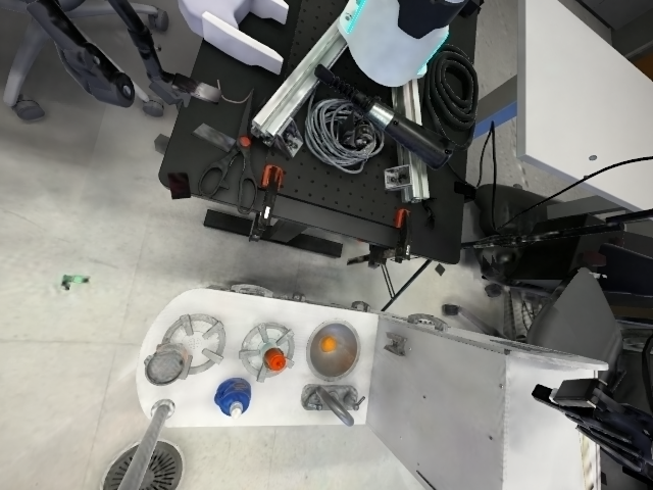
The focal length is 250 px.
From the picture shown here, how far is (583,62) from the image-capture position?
799mm

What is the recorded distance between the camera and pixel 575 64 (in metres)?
0.780

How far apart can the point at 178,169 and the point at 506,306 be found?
1692mm

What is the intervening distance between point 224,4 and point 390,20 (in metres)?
0.262

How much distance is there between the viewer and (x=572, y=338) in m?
1.054

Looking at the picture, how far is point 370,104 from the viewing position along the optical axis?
17.65 inches

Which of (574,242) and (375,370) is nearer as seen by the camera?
(375,370)

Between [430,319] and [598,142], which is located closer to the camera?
[430,319]

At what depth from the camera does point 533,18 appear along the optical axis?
2.354 feet

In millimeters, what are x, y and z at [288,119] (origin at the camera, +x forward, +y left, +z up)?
(404, 61, 199)

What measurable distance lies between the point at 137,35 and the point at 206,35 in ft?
0.384

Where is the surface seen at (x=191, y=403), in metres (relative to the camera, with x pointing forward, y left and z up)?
(0.569, 0.303, -0.356)

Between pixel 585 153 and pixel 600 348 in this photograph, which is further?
pixel 600 348

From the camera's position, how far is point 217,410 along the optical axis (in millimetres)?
586

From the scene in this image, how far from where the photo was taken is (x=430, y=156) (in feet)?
1.493

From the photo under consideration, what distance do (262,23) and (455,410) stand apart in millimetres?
798

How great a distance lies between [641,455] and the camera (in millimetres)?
278
